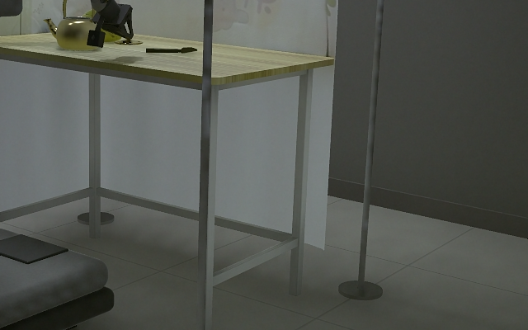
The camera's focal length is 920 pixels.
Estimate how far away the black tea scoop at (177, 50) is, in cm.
263.4
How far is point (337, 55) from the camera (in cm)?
388.6
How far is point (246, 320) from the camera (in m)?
2.67
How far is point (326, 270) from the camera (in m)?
3.10
